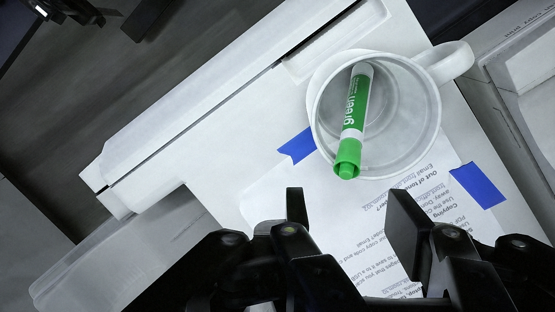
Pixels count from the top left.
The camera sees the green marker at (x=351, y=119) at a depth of 28 centimeters.
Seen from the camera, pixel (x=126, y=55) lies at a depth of 133 centimeters.
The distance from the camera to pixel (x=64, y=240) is 143 centimeters.
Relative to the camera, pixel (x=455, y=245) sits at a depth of 12 centimeters.
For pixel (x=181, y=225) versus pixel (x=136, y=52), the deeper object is pixel (x=136, y=52).
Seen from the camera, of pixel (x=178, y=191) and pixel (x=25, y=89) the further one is pixel (x=25, y=89).
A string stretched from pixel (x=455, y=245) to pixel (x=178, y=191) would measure 42 centimeters.
